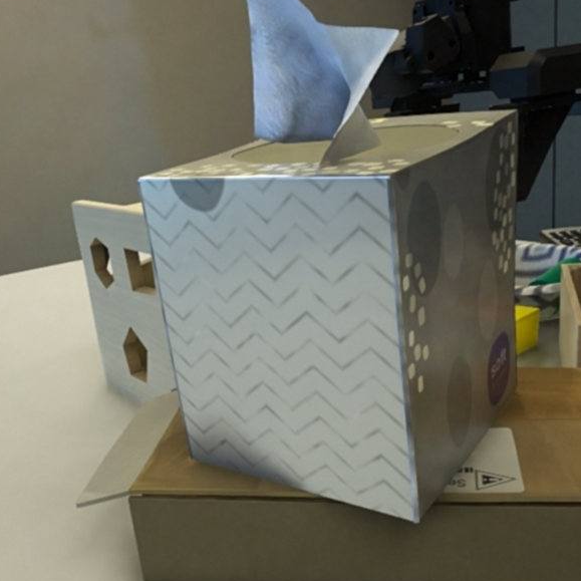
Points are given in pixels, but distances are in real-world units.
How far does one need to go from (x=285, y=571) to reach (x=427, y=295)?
13.3 centimetres

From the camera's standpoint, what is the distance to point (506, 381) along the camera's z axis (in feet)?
1.103

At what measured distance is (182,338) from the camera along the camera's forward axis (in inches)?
11.81

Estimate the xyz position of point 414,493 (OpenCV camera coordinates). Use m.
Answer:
(0.044, 0.071, 0.261)

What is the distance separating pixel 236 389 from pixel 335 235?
0.085 meters

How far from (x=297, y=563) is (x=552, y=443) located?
0.116 metres

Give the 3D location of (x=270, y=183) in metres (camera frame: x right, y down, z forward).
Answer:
(-0.007, -0.035, 0.248)

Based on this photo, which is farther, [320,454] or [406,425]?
[320,454]

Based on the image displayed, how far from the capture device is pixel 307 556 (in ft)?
0.978

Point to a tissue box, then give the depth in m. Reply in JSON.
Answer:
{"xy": [354, 296], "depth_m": 0.246}

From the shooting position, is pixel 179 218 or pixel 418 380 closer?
pixel 418 380

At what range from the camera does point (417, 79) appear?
52.0 centimetres

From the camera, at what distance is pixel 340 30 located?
0.835 ft

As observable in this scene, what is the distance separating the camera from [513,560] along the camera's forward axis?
11.18 inches

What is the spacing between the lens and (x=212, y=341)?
11.46 inches

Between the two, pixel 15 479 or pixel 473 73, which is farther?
pixel 473 73

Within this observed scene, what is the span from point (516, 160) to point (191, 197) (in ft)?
0.449

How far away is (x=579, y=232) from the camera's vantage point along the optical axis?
795mm
